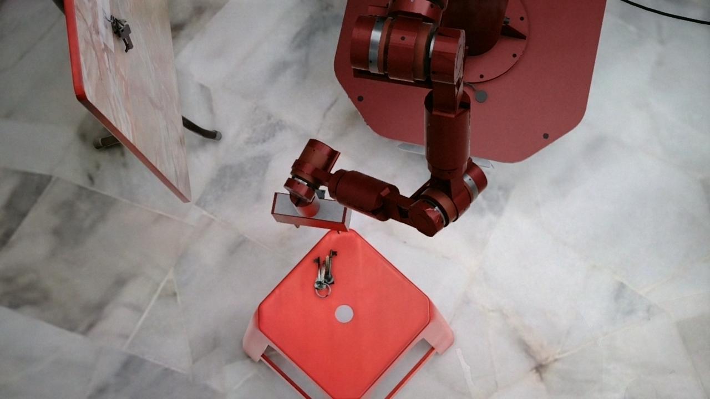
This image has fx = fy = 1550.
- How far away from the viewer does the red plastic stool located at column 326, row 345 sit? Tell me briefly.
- Approximately 3.07 metres.
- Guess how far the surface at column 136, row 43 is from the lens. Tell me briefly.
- It's 2.98 metres away.
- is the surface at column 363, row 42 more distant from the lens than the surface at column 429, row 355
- No
